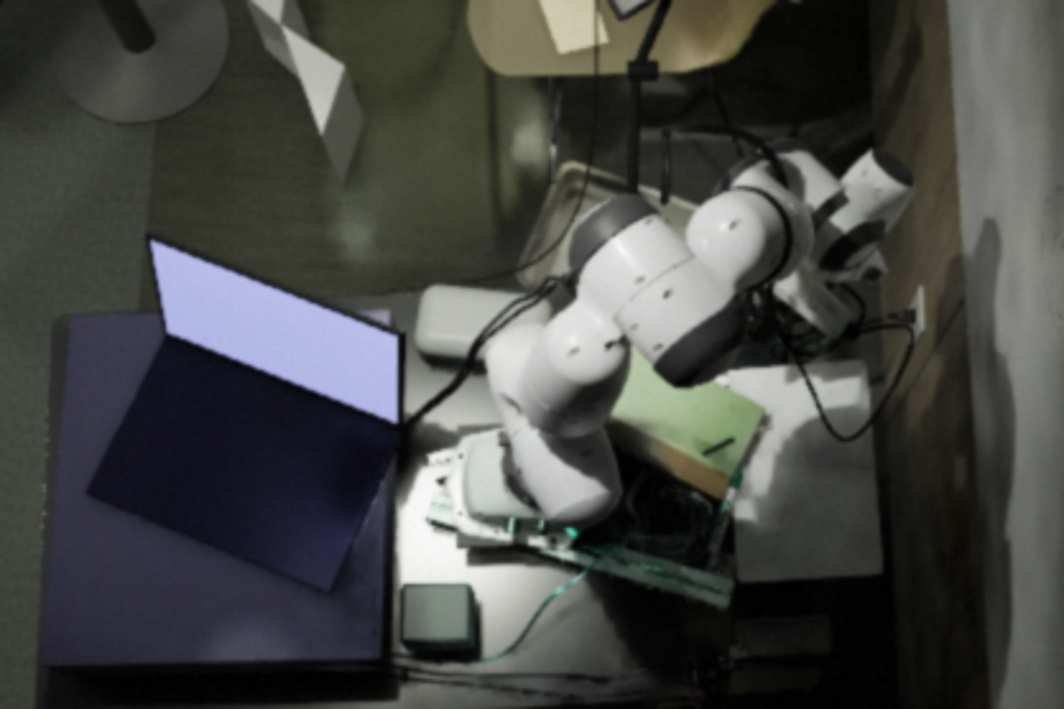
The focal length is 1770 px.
Input: The laptop — depth?
Output: 238 centimeters
Input: Am I right that the laptop is wider than 90 centimeters? Write 1 for yes and 0 for no.
Output: 0
